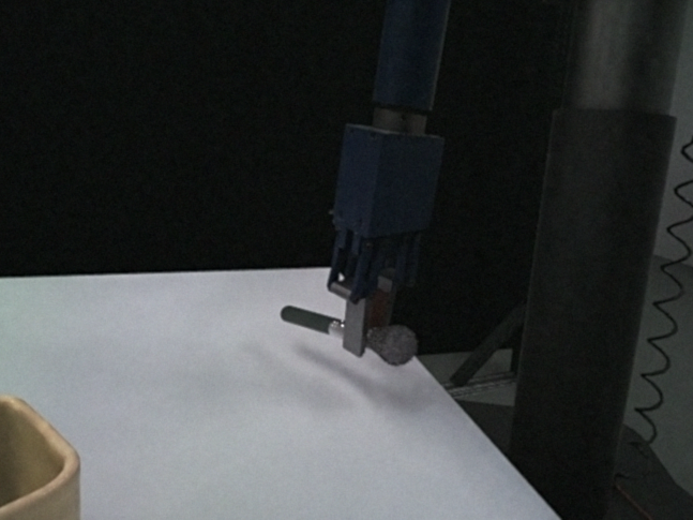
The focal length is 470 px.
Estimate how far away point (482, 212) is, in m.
1.966
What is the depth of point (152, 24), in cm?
143.1
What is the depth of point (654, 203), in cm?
61.4
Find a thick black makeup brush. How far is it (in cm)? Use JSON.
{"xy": [389, 345], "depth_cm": 39.5}
